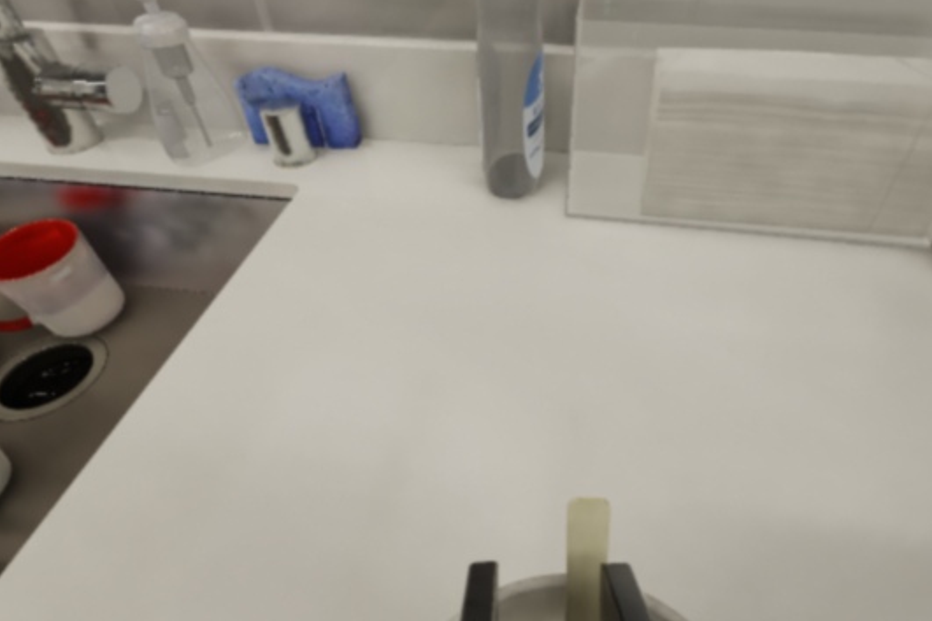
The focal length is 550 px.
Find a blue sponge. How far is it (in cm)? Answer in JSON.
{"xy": [341, 132], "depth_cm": 57.2}
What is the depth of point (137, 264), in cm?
64.9
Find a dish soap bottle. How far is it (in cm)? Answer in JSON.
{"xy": [511, 11], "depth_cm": 41.1}
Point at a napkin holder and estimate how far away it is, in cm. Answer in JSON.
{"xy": [876, 109], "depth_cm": 39.5}
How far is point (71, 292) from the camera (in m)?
0.582
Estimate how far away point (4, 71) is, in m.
0.522
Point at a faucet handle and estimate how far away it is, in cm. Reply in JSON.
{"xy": [104, 97], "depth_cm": 52.8}
